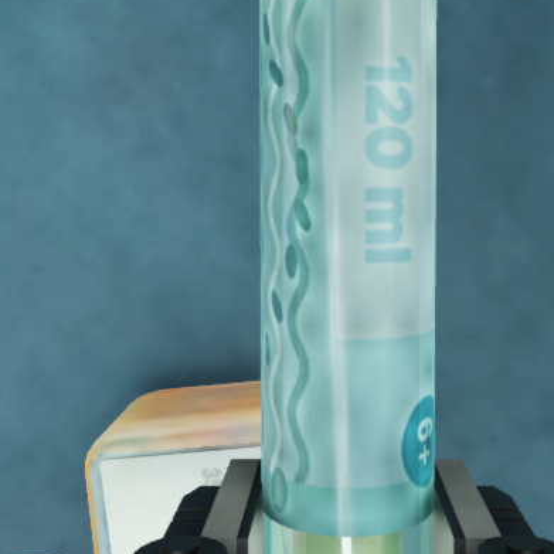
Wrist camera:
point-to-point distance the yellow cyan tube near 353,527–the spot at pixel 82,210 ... 160 millimetres
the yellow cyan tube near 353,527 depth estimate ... 129 millimetres
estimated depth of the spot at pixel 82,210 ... 262 millimetres
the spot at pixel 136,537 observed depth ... 208 millimetres
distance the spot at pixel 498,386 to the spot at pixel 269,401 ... 142 millimetres
